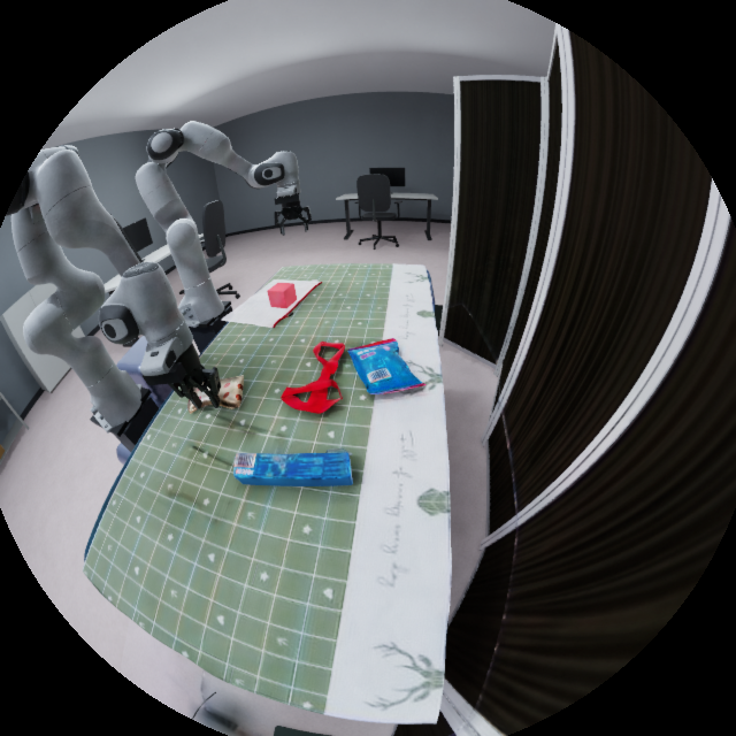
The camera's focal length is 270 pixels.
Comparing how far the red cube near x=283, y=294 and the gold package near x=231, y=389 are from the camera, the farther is the red cube.
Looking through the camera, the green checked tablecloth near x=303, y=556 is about 33 centimeters away.
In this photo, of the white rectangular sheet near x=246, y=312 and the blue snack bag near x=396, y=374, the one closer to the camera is the blue snack bag.
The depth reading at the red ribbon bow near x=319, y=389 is 58 centimeters.
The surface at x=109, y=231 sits 29 centimeters from the camera.
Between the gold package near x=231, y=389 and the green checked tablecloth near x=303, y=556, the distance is 41 centimeters.
